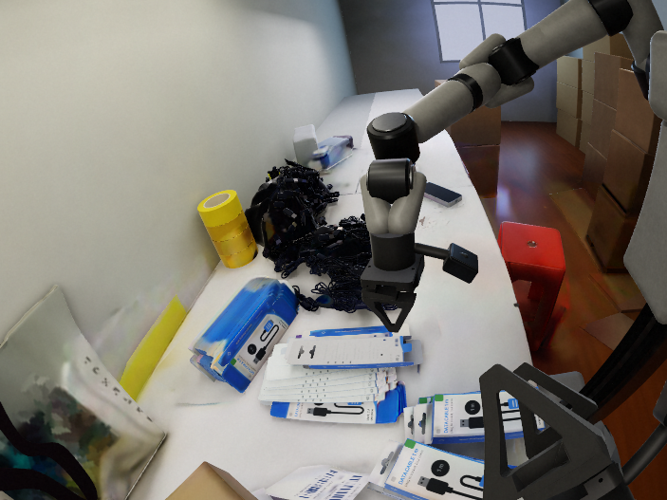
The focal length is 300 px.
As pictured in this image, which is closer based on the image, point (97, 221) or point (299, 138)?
point (97, 221)

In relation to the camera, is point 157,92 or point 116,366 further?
point 157,92

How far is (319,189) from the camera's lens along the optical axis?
1009 mm

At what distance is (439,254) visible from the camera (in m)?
0.351

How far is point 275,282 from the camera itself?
25.36 inches

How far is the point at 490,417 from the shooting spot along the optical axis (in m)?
0.130

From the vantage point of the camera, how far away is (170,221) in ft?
2.219

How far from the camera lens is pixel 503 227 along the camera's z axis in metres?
1.162

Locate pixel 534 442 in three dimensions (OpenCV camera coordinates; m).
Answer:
(0.160, 0.153, 0.165)

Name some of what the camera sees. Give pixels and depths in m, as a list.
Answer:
- printed bag (22, 396): 0.244 m
- white label (323, 481): 0.341 m

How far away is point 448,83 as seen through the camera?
14.72 inches

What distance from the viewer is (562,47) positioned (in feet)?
0.974

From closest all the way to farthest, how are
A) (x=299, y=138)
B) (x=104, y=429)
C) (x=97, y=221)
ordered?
(x=104, y=429) < (x=97, y=221) < (x=299, y=138)

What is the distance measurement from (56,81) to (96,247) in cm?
34.5

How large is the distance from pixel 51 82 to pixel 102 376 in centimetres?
55.8

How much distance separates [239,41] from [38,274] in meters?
1.088

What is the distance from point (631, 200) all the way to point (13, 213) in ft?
7.275

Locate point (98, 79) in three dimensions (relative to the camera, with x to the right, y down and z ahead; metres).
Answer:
(-0.492, -0.357, 0.415)
